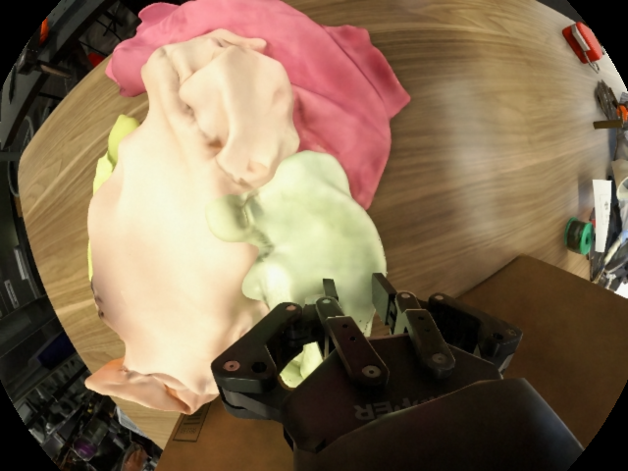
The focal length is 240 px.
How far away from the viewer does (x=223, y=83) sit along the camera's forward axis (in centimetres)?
8.4

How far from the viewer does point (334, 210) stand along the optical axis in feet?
0.497

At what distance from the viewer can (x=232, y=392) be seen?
2.67 inches

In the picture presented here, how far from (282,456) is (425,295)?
0.654 ft

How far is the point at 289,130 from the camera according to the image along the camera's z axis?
128 mm

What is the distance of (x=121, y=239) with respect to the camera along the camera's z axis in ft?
0.391

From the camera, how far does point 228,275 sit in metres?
0.137

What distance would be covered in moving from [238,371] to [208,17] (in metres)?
0.220

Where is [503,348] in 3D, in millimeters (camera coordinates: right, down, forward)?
(81, 49, 71)

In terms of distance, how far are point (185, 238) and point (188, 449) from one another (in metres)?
0.216

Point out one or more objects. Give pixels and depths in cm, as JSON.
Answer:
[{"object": "peach cloth", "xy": [148, 260], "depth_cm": 12.7}, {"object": "small green spool", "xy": [583, 238], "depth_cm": 17.6}]

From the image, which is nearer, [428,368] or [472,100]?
[428,368]

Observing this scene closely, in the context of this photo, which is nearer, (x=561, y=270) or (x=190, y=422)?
(x=561, y=270)

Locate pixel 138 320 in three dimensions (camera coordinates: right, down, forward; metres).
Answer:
(-0.124, 0.060, 0.129)

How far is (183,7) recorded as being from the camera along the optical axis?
10.2 cm

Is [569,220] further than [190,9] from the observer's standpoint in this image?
Yes

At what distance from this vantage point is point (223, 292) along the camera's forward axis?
0.135m

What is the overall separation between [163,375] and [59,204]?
0.851 feet
